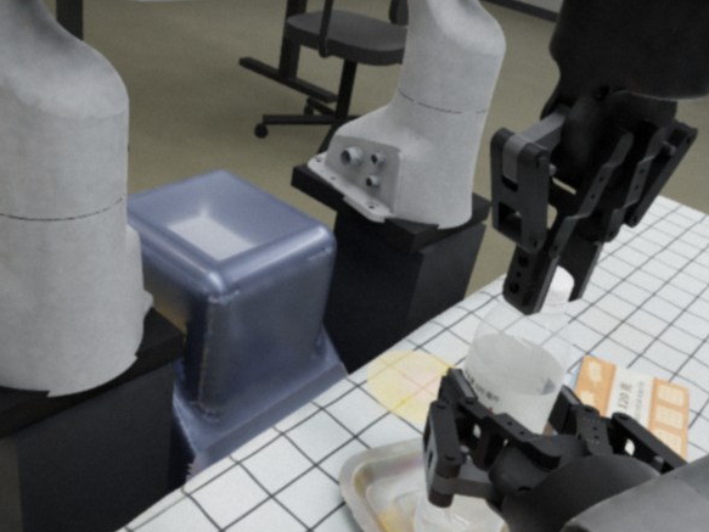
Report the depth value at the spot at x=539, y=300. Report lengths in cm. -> 38.3
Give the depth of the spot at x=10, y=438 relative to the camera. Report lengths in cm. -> 52.4
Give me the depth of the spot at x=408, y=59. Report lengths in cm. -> 83.4
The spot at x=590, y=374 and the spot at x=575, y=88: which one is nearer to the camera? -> spot at x=575, y=88
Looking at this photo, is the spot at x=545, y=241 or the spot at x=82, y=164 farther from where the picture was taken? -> spot at x=82, y=164
